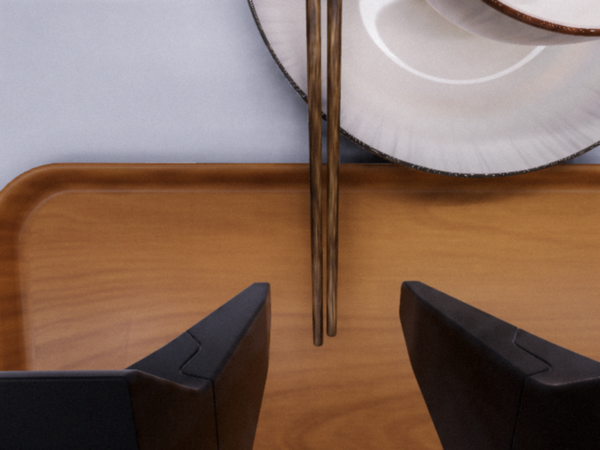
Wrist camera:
What move in the gripper's own frame would carry the fingertips to the spot at column 544, row 40 in millimeters?

right by 63 mm, up by 65 mm, forward by 38 mm

how much further forward from the fingertips to the brown wooden chopstick at column 333, row 211
(Unit: millimeters)

49 mm

How far would the fingers have to move in a straight line to touch the spot at column 105, row 56 in millimeters?

147 mm

Which horizontal and vertical shift centers the end effector on the spot at column 414, row 33 in millimeters?

right by 39 mm, up by 73 mm

How big a vertical shift, in the gripper's own frame, aims the gripper at the brown wooden chopstick at column 333, row 211 in millimeters?

up by 10 mm

Question for the scene: gripper goes 200 mm ahead in its facing direction — is the spot at column 414, row 33 still beyond it? Return a boolean.

false

